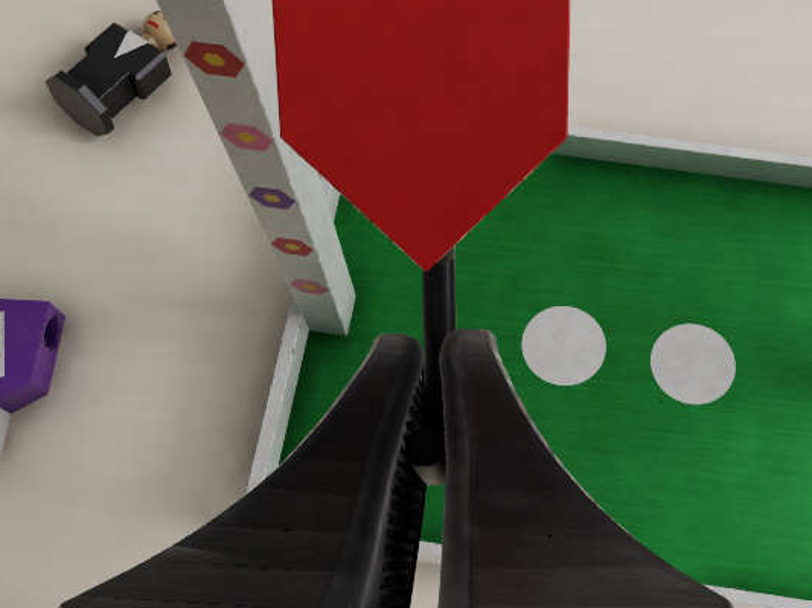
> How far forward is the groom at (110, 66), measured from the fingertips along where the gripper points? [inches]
Approx. 10.2 inches.
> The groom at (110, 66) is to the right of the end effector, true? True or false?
false
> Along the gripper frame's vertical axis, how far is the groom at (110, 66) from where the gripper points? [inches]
1.3 inches down.
